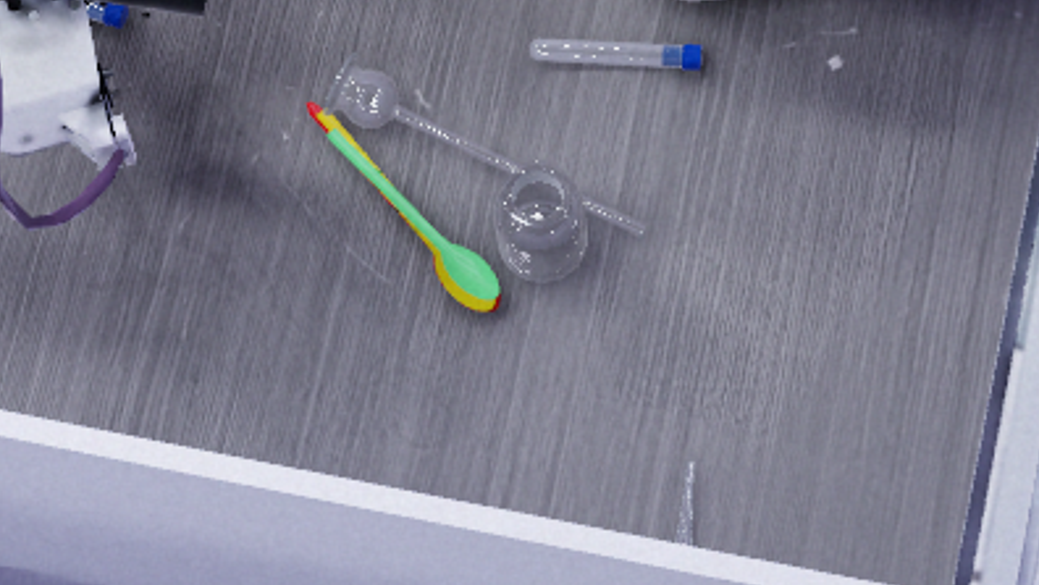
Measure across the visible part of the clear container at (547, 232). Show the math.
Real span ≈ 4.3 cm
Edge pixels: (496, 226), (585, 216)
Apparent span = √((585 - 496)² + (226 - 216)²) = 90 px
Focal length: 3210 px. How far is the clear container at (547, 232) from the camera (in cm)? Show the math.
Depth = focal length × real span / apparent span = 3210 × 4.3 / 90 = 153.4 cm
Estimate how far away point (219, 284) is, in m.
1.614
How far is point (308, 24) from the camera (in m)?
1.656
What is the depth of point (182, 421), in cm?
159.2
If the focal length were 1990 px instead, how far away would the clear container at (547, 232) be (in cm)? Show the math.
Depth = focal length × real span / apparent span = 1990 × 4.3 / 90 = 95.1 cm
